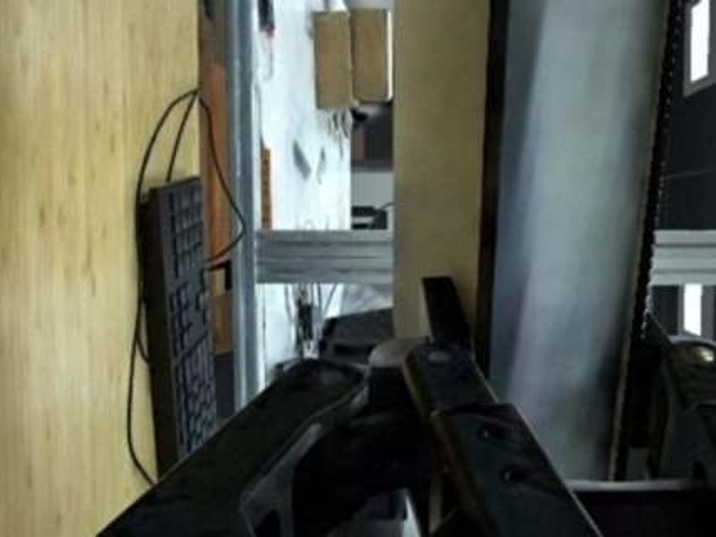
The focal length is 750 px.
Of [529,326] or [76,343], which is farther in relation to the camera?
[76,343]

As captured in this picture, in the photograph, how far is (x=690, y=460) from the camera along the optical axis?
105 mm

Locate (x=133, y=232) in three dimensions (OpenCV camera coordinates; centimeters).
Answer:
(-17.9, -2.9, 60.3)

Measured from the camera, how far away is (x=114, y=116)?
1.863 ft

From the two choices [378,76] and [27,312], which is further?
[378,76]

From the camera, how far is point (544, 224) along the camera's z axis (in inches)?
5.17

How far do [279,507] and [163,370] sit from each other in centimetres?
55.1

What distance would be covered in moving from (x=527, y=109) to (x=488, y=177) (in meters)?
0.013

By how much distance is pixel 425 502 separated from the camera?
0.126 m

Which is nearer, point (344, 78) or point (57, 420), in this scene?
point (57, 420)

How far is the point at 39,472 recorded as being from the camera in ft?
1.520

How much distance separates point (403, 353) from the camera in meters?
0.140

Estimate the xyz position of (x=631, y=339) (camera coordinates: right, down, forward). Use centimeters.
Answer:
(5.1, 1.3, 13.7)

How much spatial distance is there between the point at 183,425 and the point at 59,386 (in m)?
0.183

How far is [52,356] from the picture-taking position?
1.571 feet

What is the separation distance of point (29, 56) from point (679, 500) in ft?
1.492

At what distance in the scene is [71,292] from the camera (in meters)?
0.502
